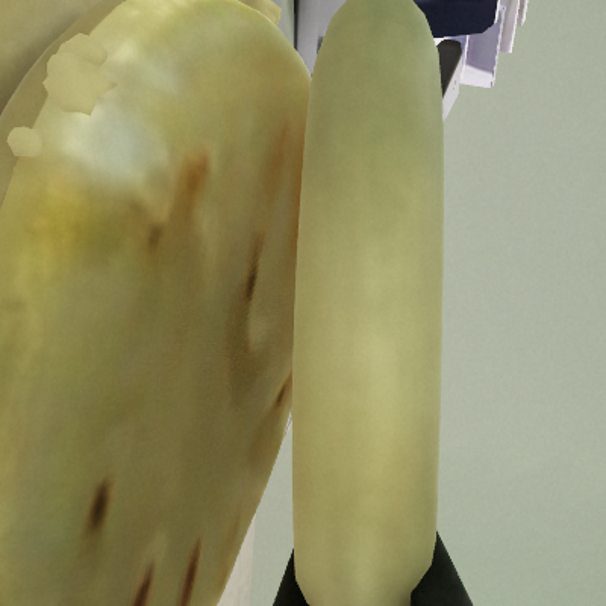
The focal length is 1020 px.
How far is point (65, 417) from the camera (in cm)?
10.5
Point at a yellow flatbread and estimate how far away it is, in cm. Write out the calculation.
Pixel: (381, 306)
Endpoints: (295, 301), (442, 304)
Apparent size = sqrt((442 - 295)**2 + (304 - 301)**2) = 147 px
Actual size ~ 1.5 cm
Depth = focal length * actual size / apparent size = 1020 * 1.5 / 147 = 10.4 cm
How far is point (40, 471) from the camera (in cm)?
10.4
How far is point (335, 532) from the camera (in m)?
0.098
